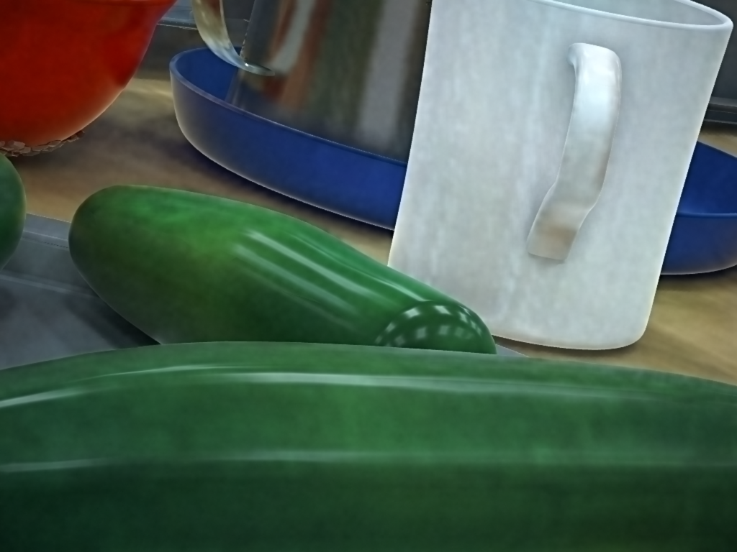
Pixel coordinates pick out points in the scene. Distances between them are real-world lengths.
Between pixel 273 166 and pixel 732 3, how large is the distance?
0.351 m

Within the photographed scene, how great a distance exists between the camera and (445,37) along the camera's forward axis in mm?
707

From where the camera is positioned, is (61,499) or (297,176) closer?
(61,499)

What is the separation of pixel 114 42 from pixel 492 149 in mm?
124

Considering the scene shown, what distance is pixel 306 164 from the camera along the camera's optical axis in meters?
0.801

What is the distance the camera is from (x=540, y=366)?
492 millimetres

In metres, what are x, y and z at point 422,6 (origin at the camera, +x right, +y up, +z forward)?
(0.015, 0.074, 0.825)

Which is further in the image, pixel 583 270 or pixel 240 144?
pixel 240 144

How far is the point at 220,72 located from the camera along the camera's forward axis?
0.913 meters

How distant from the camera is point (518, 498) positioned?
18.60 inches

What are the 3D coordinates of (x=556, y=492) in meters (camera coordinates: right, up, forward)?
(0.030, -0.034, 0.476)

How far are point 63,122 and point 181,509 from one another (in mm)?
351

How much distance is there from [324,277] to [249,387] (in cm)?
12.2

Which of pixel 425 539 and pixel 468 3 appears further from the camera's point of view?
pixel 468 3

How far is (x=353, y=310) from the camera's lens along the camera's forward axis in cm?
56.4

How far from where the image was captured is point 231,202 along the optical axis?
0.613m

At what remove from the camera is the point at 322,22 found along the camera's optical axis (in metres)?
0.826
